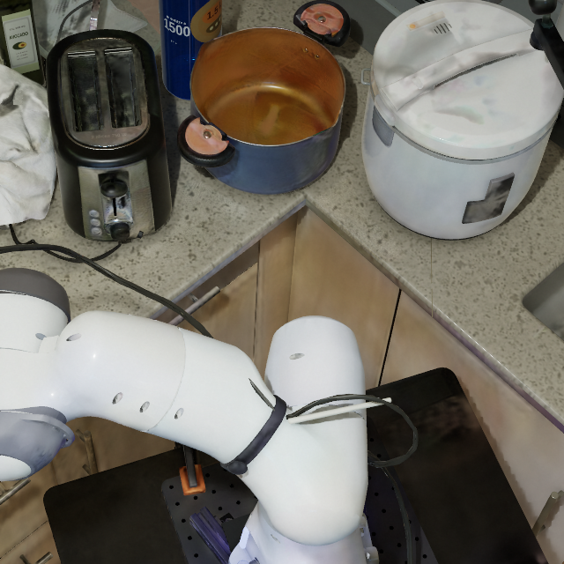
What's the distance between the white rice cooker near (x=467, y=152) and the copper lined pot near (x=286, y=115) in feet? about 1.3 feet
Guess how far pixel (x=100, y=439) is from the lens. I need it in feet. about 6.9 feet
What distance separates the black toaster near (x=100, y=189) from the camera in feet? about 5.9 feet
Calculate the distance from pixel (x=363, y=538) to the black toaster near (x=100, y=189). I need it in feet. about 1.9 feet
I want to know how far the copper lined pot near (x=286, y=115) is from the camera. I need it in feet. about 6.7 feet
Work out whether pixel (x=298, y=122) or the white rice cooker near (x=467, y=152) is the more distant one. pixel (x=298, y=122)
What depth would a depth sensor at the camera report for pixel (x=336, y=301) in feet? about 7.1 feet
